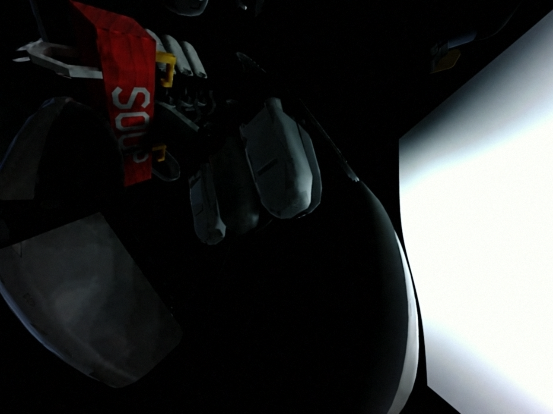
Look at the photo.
(1) Please compute the straight-line distance between the red slat at 125,45 and point 234,143. Give it in millimeters. Tell me briefly.
Solution: From the red slat at 125,45 to point 234,143 it is 57mm.
(2) distance camera the red slat at 125,45
Give it in millimeters. Answer in a sentence.
Solution: The z-distance from the camera to the red slat at 125,45 is 66mm.
(3) What's the camera's distance to point 61,25? Give it in millimeters. Tell me briefly.
Solution: The depth of point 61,25 is 120mm.
(4) Give an estimate of the distance between point 182,116 and point 99,117. Give it in millimeters. Tell me briefly.
Solution: The real-world distance between point 182,116 and point 99,117 is approximately 41mm.
(5) What's the 3D distance point 262,281 to point 61,25? Give it in millimeters. Tell me briefly.
Solution: The Euclidean distance from point 262,281 to point 61,25 measures 208mm.
(6) From where this photo was taken, how far away is point 130,33? Give it in millimeters. Tell me briefly.
Solution: The picture puts point 130,33 at a depth of 66mm.
(7) From the camera, how far is point 99,117? Give it in millimeters. Tell me briefly.
Solution: The distance between the lens and point 99,117 is 74mm.
(8) Are the camera and point 234,143 separated by more than 40mm? Write 1 for yes and 0 for no.
Solution: 1
